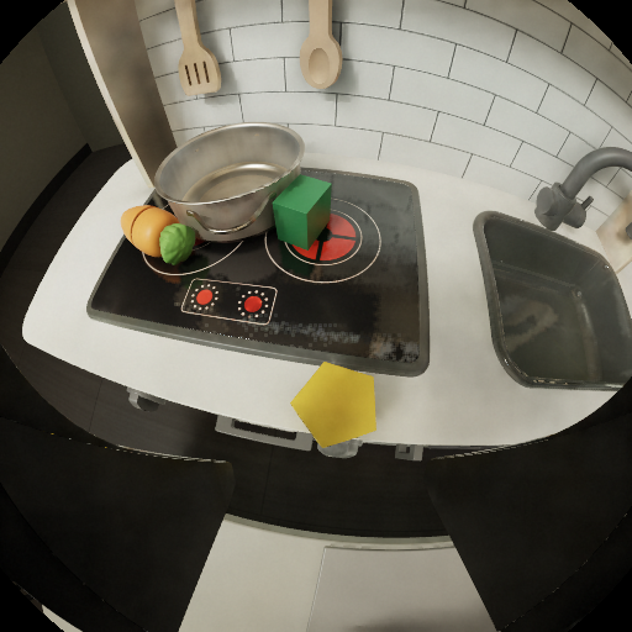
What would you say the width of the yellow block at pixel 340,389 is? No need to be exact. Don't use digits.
Four centimetres

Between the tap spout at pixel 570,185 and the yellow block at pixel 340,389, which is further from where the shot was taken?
The tap spout

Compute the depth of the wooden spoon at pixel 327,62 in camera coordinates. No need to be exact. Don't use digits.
Sixteen centimetres

